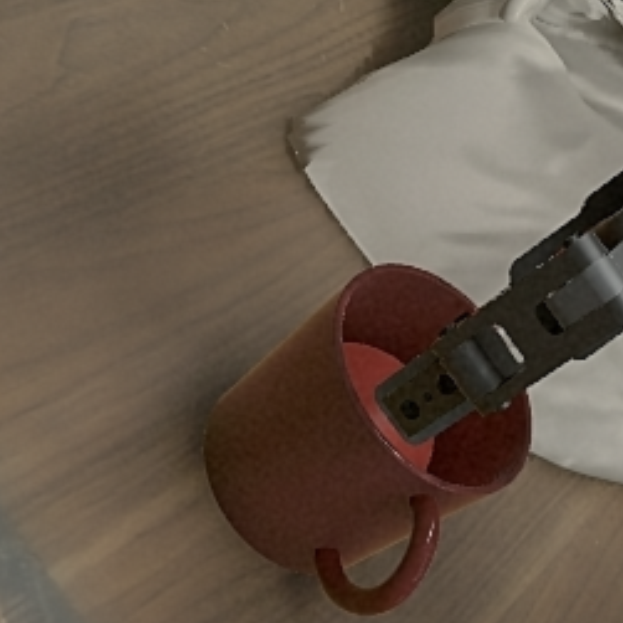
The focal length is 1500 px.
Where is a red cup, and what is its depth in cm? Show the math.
Pixel: (301, 495)
Edge pixels: (280, 344), (451, 514)
Span in the image = √((451 - 280)² + (514 - 344)²) = 241 px
Actual span ≈ 7.9 cm
Distance = focal length · actual span / span in the image = 1500 · 7.9 / 241 = 49.2 cm
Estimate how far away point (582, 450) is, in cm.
65.2
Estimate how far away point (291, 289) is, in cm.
58.6
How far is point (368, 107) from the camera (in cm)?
62.1
